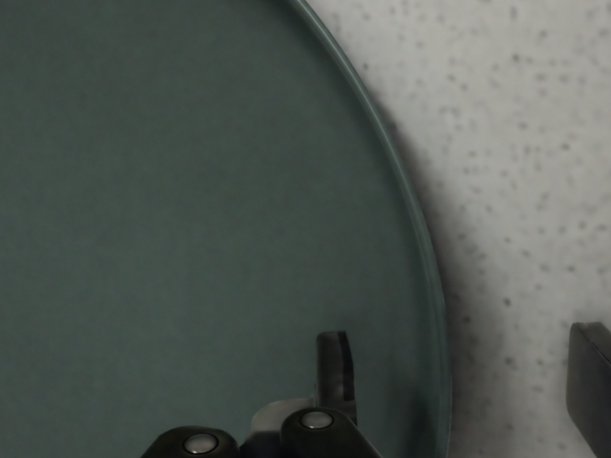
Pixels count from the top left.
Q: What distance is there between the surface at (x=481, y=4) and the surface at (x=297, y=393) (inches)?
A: Approximately 4.3 in
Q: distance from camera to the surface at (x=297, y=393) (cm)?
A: Approximately 21.3 cm
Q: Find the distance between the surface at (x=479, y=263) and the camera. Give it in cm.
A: Approximately 19.1 cm
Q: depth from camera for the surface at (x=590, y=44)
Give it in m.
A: Approximately 0.169 m
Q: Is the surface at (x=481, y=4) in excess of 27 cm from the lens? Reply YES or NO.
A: NO
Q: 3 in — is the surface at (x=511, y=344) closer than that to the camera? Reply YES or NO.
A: NO
